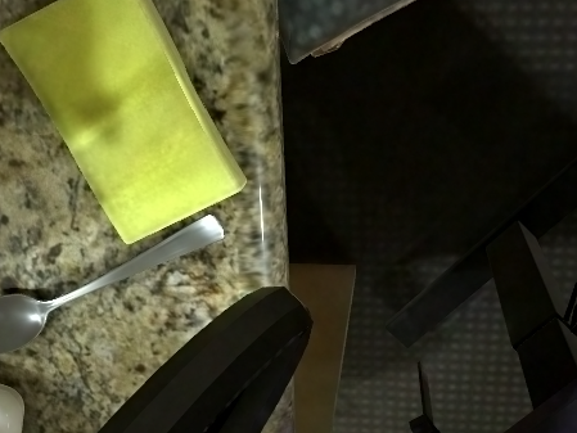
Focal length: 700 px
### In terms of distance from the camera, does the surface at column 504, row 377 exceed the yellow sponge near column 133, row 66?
Yes.

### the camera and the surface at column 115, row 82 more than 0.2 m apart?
Yes.

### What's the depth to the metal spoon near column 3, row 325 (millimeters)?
Its depth is about 416 mm.

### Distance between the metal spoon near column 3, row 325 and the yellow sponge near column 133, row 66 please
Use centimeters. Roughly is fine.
~18 cm

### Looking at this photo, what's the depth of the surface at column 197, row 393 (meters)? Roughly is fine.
0.06 m.

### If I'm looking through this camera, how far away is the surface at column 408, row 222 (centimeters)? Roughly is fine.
Depth: 136 cm.

